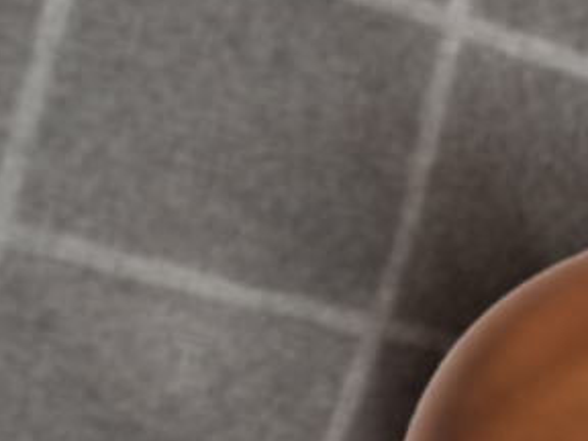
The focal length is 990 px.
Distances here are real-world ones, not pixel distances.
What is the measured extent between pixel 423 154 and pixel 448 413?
0.124 feet

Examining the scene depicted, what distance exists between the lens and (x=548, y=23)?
12.7 cm

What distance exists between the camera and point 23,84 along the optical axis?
0.367ft

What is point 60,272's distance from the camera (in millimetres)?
114

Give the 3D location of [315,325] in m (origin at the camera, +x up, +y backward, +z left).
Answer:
(-0.013, -0.124, -0.003)

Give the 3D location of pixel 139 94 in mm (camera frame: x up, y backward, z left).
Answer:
(15, -114, 18)

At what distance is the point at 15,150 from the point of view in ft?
0.366

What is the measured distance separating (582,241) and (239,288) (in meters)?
0.047

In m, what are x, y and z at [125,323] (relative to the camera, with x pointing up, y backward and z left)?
(-0.012, -0.118, 0.020)

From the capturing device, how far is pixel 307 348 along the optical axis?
0.408 feet

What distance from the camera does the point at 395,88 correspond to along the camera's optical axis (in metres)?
0.122

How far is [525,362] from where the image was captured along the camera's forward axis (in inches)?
3.62

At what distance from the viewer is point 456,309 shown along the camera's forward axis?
0.422ft

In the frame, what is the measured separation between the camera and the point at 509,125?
12.8cm
